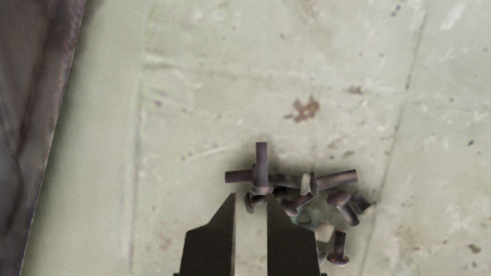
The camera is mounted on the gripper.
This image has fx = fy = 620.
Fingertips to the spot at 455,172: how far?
85 mm
